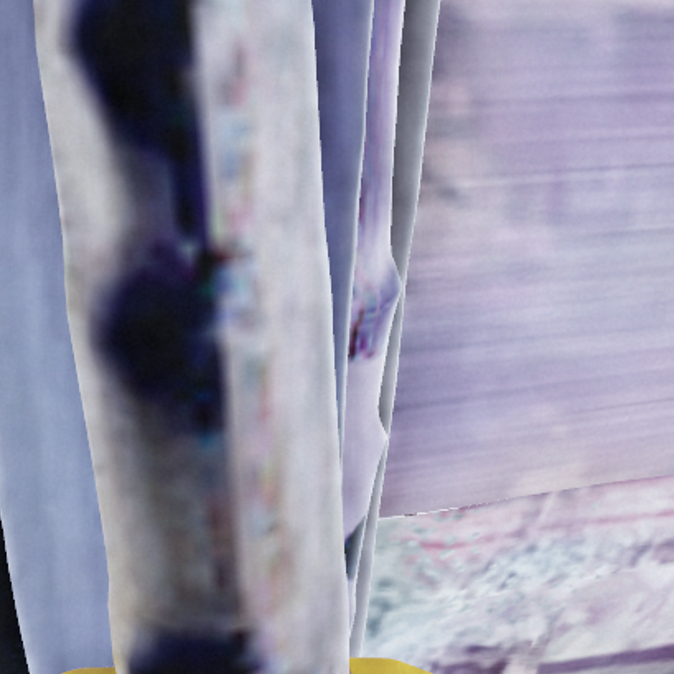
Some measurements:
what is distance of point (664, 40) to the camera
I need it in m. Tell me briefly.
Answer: Around 0.173 metres.
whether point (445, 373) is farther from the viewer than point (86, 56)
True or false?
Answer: True
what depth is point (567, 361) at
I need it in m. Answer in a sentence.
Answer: It's about 0.198 metres away.
